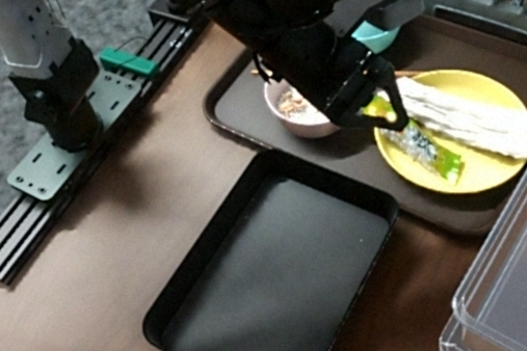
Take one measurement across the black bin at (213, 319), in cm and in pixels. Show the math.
Actual span ≈ 18.4 cm
Edge pixels: (199, 235), (349, 313)
Span in pixels = √((349 − 199)² + (313 − 235)²) = 169 px
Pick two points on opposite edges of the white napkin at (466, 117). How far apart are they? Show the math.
Actual span ≈ 5.1 cm
Edge pixels: (461, 141), (471, 101)
Span in pixels = √((471 − 461)² + (141 − 101)²) = 41 px
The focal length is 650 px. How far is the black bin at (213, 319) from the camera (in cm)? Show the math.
Distance = focal length × actual span / span in pixels = 650 × 18.4 / 169 = 70.8 cm
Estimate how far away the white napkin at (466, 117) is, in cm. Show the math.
Distance = focal length × actual span / span in pixels = 650 × 5.1 / 41 = 80.9 cm
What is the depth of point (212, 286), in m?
0.730
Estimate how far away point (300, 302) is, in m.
0.707
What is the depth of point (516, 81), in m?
0.844
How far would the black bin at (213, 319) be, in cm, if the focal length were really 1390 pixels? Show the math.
Distance = focal length × actual span / span in pixels = 1390 × 18.4 / 169 = 151.3 cm
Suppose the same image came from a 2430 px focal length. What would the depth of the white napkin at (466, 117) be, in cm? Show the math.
Distance = focal length × actual span / span in pixels = 2430 × 5.1 / 41 = 302.3 cm
